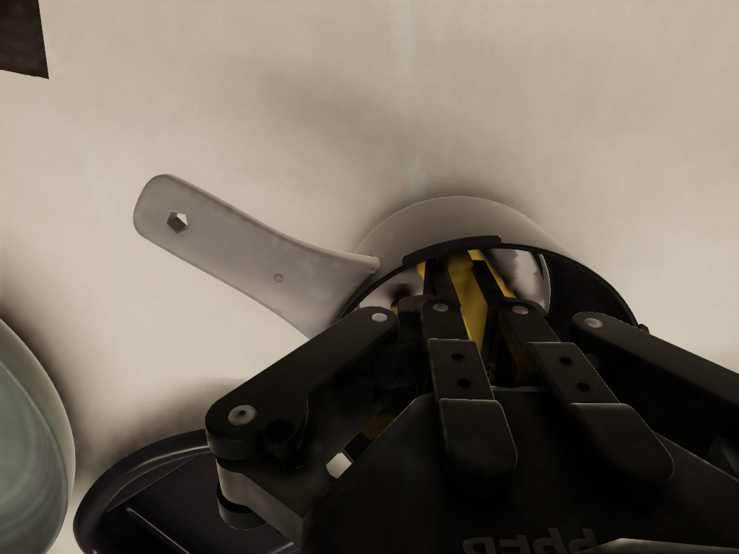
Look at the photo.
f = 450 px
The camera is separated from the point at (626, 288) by 23 centimetres.
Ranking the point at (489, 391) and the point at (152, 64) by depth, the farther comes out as the point at (152, 64).
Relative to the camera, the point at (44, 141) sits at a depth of 20 centimetres.
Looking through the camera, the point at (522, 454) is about 8 centimetres away.
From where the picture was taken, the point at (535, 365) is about 10 centimetres away.
